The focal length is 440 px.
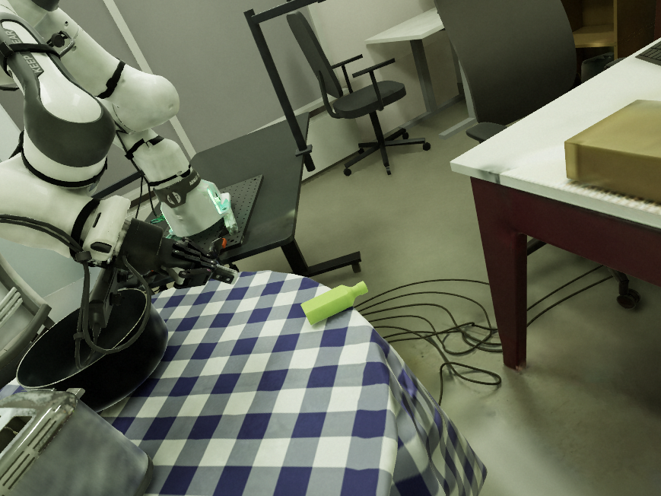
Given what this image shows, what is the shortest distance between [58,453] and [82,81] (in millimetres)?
767

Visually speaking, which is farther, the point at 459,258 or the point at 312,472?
the point at 459,258

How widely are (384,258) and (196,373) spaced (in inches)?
60.30

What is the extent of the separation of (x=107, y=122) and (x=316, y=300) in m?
0.414

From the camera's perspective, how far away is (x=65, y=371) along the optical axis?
34.72 inches

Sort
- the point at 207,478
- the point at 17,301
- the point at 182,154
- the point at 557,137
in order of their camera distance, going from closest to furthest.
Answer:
the point at 207,478 < the point at 557,137 < the point at 182,154 < the point at 17,301

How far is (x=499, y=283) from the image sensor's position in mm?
1214

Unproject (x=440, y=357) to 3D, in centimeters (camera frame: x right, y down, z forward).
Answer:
(39.2, 39.4, 156.8)

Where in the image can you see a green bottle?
(330, 306)

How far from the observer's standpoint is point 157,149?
3.603 ft

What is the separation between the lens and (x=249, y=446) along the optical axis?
60.1 cm

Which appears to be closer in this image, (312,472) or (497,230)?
(312,472)

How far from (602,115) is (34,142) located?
1.121 metres

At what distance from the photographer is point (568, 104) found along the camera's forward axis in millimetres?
1139

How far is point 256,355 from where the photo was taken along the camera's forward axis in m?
0.753

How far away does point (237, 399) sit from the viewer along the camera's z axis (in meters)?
0.683

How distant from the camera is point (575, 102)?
1136 millimetres

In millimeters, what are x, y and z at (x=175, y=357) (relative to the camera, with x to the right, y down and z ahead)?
(-291, 206, 832)
